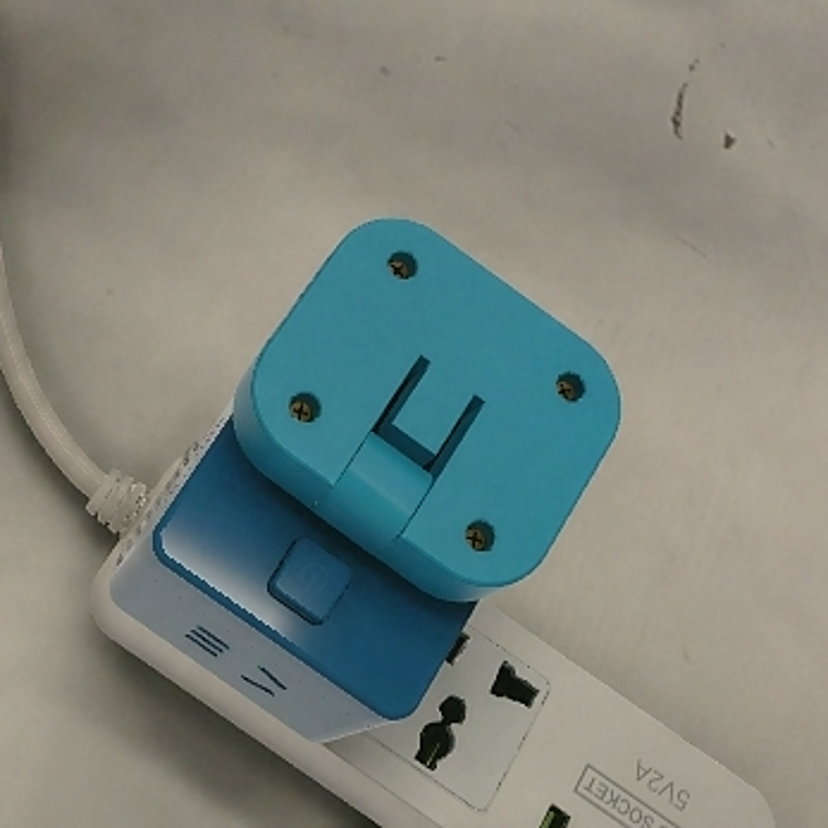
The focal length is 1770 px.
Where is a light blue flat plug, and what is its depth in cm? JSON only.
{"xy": [418, 342], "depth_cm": 33.6}
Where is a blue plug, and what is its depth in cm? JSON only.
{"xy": [266, 628], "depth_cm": 32.9}
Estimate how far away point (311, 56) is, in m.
0.478
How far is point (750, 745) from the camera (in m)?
0.439
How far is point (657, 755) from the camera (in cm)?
40.0
